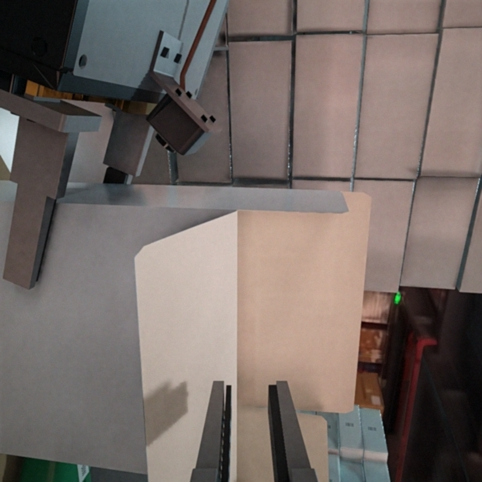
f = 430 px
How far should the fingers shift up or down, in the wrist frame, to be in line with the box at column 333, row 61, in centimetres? Up 15.4 centimetres
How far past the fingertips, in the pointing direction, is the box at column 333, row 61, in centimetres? About 30.4 centimetres
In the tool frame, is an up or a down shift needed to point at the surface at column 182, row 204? Up
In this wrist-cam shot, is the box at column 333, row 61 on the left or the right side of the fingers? Right
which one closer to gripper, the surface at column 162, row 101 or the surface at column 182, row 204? The surface at column 182, row 204
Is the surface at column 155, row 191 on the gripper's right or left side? Left
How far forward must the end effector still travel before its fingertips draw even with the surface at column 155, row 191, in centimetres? About 8.2 centimetres
